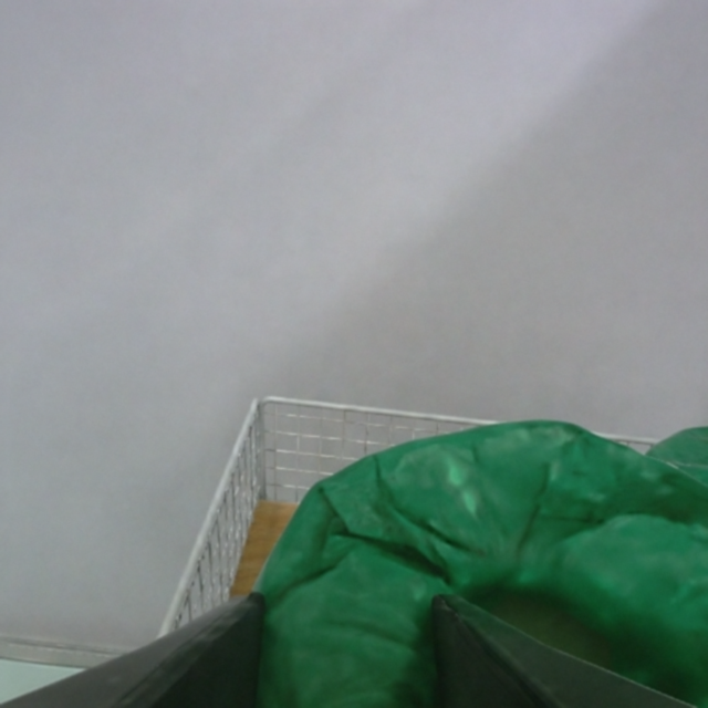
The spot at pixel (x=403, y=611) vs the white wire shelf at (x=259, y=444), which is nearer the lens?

It's the spot at pixel (x=403, y=611).

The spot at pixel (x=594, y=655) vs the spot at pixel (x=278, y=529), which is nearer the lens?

It's the spot at pixel (x=594, y=655).

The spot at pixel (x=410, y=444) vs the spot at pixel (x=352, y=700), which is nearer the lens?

It's the spot at pixel (x=352, y=700).

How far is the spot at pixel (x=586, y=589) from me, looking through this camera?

It's 10.7 centimetres away.

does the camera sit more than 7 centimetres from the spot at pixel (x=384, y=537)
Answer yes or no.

yes

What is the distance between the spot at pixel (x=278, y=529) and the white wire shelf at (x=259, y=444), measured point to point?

Around 4.9 centimetres, point to point.

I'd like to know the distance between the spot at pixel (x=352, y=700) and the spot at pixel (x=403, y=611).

Just about 1.7 centimetres.

